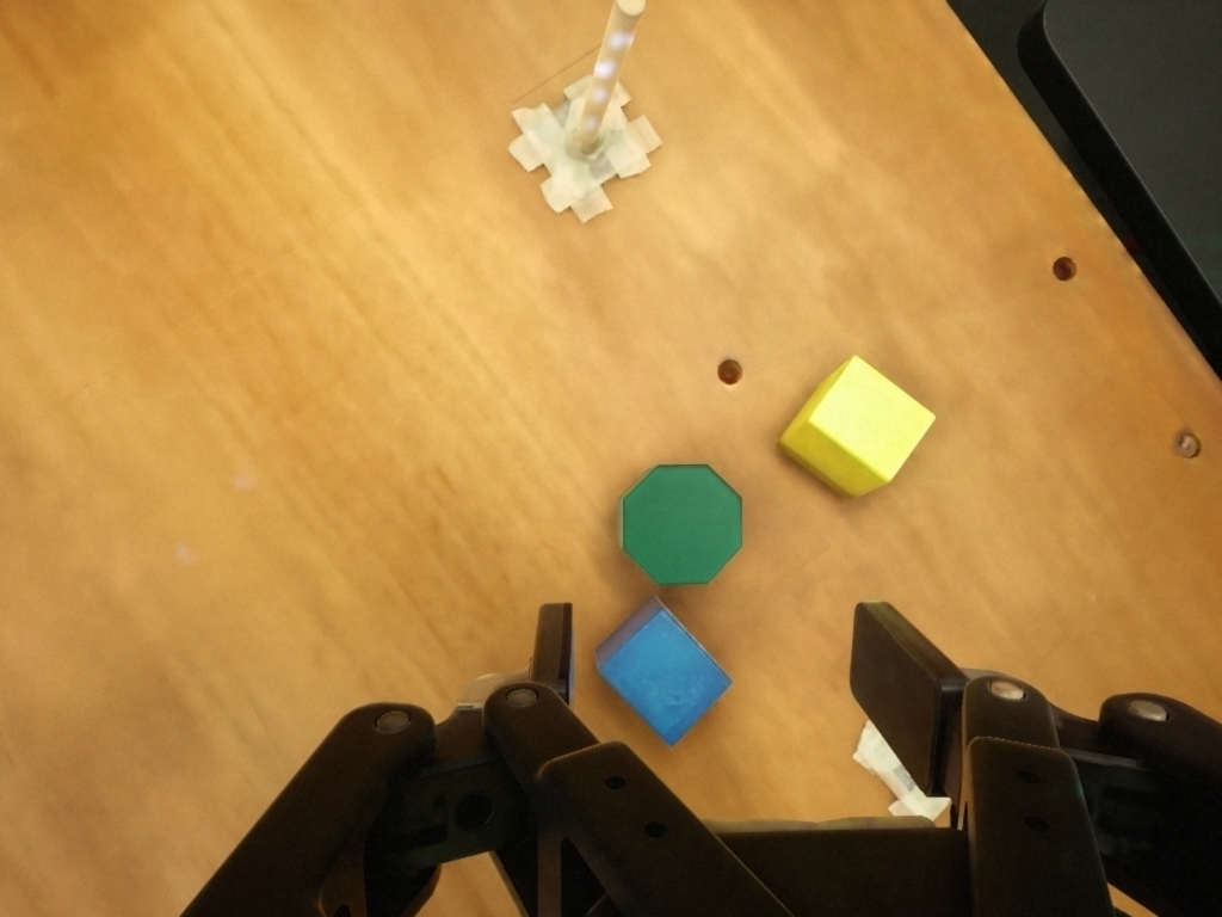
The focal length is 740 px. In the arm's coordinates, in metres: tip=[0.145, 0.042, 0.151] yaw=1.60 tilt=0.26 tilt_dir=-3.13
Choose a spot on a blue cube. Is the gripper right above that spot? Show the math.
Blue cube: pixel (664, 691)
Where the gripper would land: (660, 580)
Gap right in the picture ≈ -0.002 m
Gap up in the picture ≈ -0.031 m
Picture right, in the arm's axes = (cos(yaw), sin(yaw)) = (cos(1.60), sin(1.60)) = (-0.029, 1.000)
Picture up, in the arm's axes = (-sin(yaw), cos(yaw)) = (-1.000, -0.029)
Move = gap right × picture right + gap up × picture up = -0.002 × (-0.029, 1.000) + (-0.031) × (-1.000, -0.029) = (0.031, -0.001) m
Goal = tip + move = (0.145, 0.042) + (0.031, -0.001) = (0.176, 0.041) m
Distance to move = √(0.031² + (-0.001)²) = 0.031 m
Lined up (within 0.02 m)? 0.031 ≥ 0.02, so no
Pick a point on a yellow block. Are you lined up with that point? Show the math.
Yellow block: pixel (846, 429)
Where the gripper would land: (660, 580)
Gap right in the picture ≈ 0.059 m
Gap up in the picture ≈ 0.052 m
Picture right, in the arm's axes = (cos(yaw), sin(yaw)) = (cos(1.60), sin(1.60)) = (-0.029, 1.000)
Picture up, in the arm's axes = (-sin(yaw), cos(yaw)) = (-1.000, -0.029)
Move = gap right × picture right + gap up × picture up = 0.059 × (-0.029, 1.000) + 0.052 × (-1.000, -0.029) = (-0.054, 0.057) m
Goal = tip + move = (0.145, 0.042) + (-0.054, 0.057) = (0.091, 0.099) m
Distance to move = √((-0.054)² + 0.057²) = 0.079 m
Lined up (within 0.02 m)? 0.079 ≥ 0.02, so no
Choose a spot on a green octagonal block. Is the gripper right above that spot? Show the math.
Green octagonal block: pixel (687, 514)
Where the gripper would land: (660, 580)
Gap right in the picture ≈ 0.005 m
Gap up in the picture ≈ 0.025 m
Picture right, in the arm's axes = (cos(yaw), sin(yaw)) = (cos(1.60), sin(1.60)) = (-0.029, 1.000)
Picture up, in the arm's axes = (-sin(yaw), cos(yaw)) = (-1.000, -0.029)
Move = gap right × picture right + gap up × picture up = 0.005 × (-0.029, 1.000) + 0.025 × (-1.000, -0.029) = (-0.025, 0.004) m
Goal = tip + move = (0.145, 0.042) + (-0.025, 0.004) = (0.120, 0.046) m
Distance to move = √((-0.025)² + 0.004²) = 0.025 m
Lined up (within 0.02 m)? 0.025 ≥ 0.02, so no
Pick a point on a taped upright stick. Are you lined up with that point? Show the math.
Taped upright stick: pixel (603, 142)
Where the gripper would land: (660, 580)
Gap right in the picture ≈ -0.019 m
Gap up in the picture ≈ 0.160 m
Picture right, in the arm's axes = (cos(yaw), sin(yaw)) = (cos(1.60), sin(1.60)) = (-0.029, 1.000)
Picture up, in the arm's axes = (-sin(yaw), cos(yaw)) = (-1.000, -0.029)
Move = gap right × picture right + gap up × picture up = -0.019 × (-0.029, 1.000) + 0.160 × (-1.000, -0.029) = (-0.159, -0.024) m
Goal = tip + move = (0.145, 0.042) + (-0.159, -0.024) = (-0.014, 0.018) m
Distance to move = √((-0.159)² + (-0.024)²) = 0.161 m
Lined up (within 0.02 m)? 0.161 ≥ 0.02, so no
